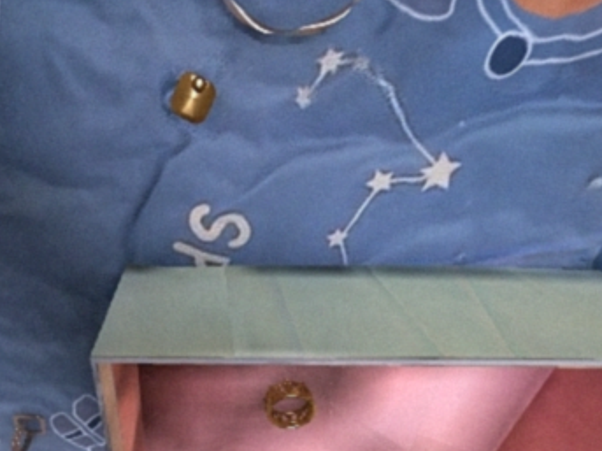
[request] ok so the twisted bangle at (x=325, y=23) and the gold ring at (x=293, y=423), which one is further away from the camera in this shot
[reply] The gold ring.
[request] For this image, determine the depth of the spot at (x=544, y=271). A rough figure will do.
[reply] About 0.18 m.
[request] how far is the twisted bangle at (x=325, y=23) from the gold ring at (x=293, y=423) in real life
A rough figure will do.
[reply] Around 0.16 m, point to point.
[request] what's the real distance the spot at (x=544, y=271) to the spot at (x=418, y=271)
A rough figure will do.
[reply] ~0.06 m
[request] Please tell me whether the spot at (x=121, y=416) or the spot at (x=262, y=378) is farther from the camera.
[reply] The spot at (x=262, y=378), by depth.
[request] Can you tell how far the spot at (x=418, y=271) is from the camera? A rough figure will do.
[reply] Approximately 0.16 m.
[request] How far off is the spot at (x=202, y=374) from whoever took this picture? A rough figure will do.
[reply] Somewhere near 0.15 m.
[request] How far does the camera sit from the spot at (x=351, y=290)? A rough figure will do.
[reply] 0.14 m or so.
